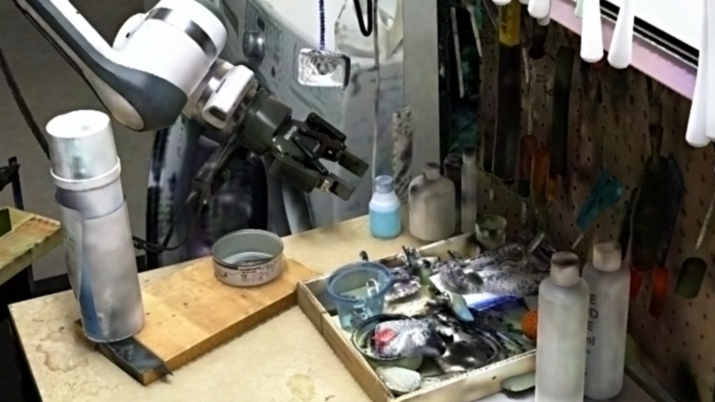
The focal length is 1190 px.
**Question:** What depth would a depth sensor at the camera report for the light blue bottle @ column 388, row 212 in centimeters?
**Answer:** 153 cm

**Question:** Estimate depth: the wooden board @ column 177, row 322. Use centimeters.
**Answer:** 137 cm

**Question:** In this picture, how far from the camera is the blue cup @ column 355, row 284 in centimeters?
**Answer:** 139 cm

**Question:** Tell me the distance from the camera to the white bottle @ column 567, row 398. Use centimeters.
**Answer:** 121 cm

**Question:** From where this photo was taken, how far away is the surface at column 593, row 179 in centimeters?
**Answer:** 134 cm

